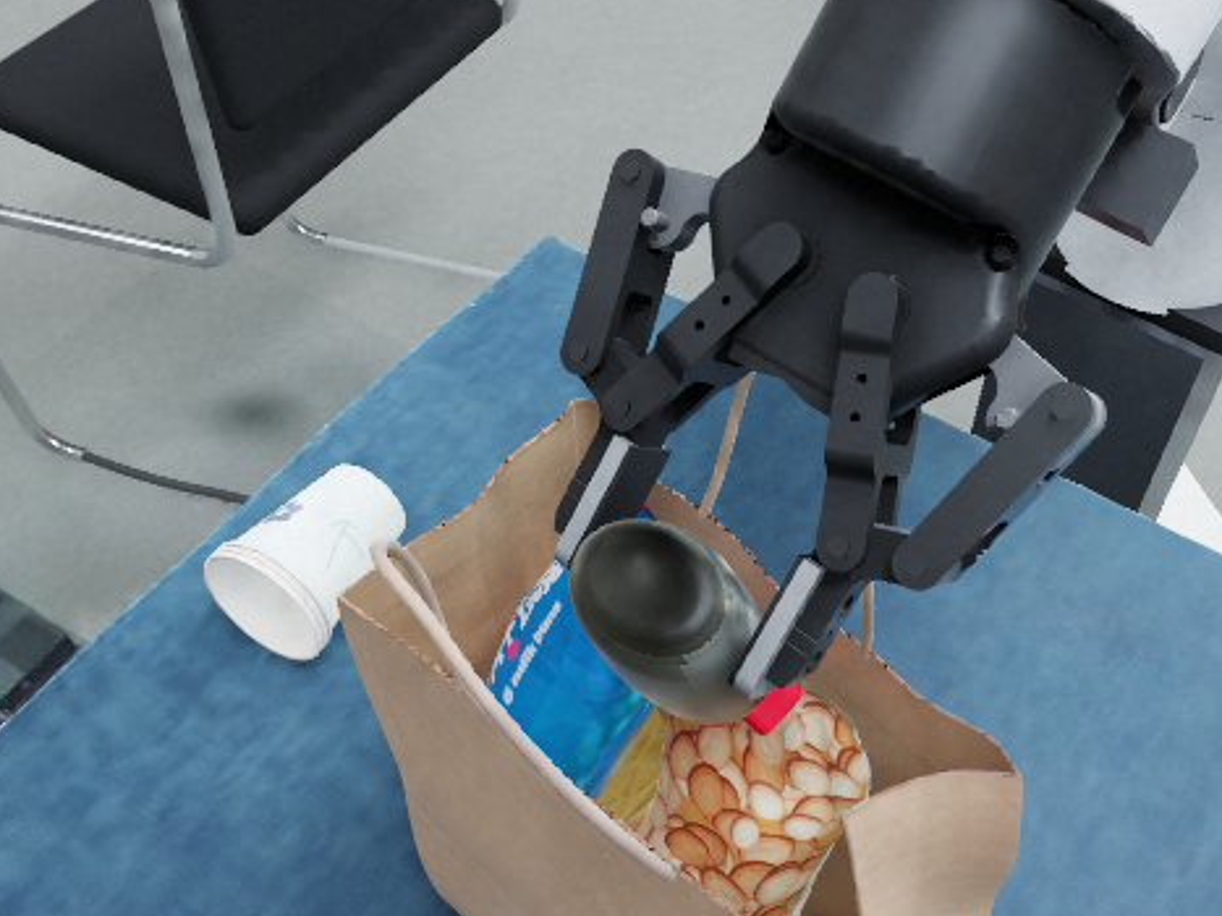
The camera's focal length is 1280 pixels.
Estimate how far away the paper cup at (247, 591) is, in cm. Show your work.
Physical span ~ 7.4 cm
Endpoints: (207, 558), (319, 652)
Span in pixels = sqrt((319 - 207)**2 + (652 - 558)**2) = 146 px
Distance from the camera = focal length * physical span / span in pixels = 1280 * 7.4 / 146 = 64.9 cm
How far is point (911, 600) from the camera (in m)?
0.71
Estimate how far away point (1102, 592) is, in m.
0.71
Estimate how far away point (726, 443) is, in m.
0.40
